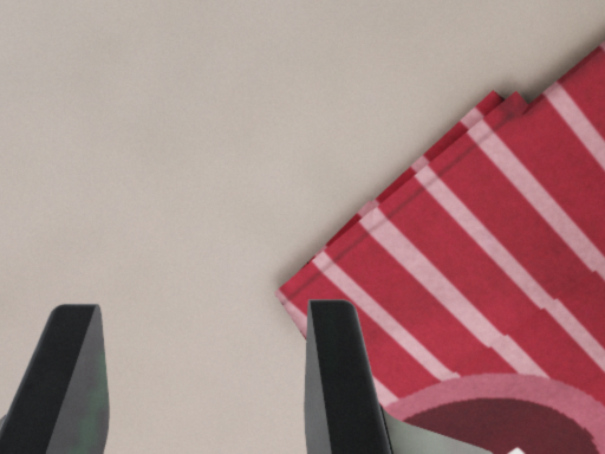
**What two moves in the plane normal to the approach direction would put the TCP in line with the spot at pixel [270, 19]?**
1.4 cm to the right and 1.0 cm up.

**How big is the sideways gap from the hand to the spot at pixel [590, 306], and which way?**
15.0 cm to the right.

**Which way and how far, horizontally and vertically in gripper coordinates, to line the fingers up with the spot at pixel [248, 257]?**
0.7 cm to the right and 8.8 cm down.

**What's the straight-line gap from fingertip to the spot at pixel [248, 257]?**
22.1 cm.

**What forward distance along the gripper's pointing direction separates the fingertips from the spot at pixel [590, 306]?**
19.4 cm.

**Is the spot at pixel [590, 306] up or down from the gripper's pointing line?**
Down.

